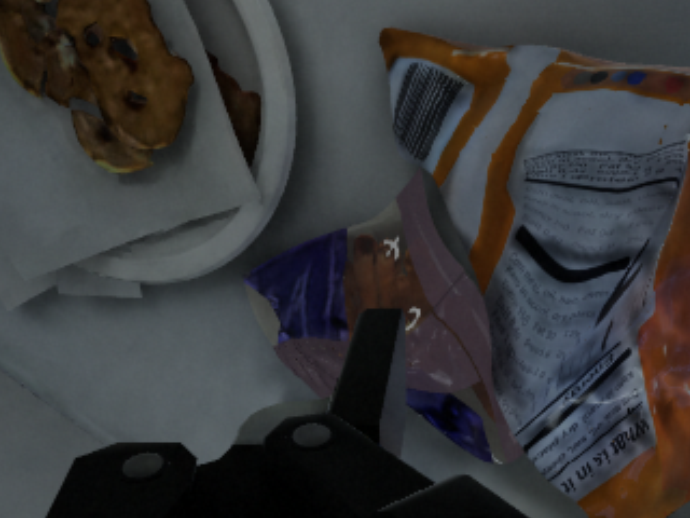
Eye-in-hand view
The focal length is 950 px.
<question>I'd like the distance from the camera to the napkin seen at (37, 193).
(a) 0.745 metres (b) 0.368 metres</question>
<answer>b</answer>
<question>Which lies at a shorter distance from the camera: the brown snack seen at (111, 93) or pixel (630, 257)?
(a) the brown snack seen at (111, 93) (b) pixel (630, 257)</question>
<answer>b</answer>
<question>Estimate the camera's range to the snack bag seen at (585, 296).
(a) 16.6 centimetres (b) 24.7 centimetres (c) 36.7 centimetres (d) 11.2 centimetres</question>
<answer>b</answer>
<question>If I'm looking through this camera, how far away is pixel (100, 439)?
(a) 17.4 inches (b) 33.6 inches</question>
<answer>a</answer>
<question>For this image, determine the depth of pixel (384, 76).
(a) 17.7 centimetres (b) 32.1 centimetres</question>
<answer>b</answer>
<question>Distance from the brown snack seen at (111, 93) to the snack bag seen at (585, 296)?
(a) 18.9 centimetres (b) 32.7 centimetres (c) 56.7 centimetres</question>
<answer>a</answer>
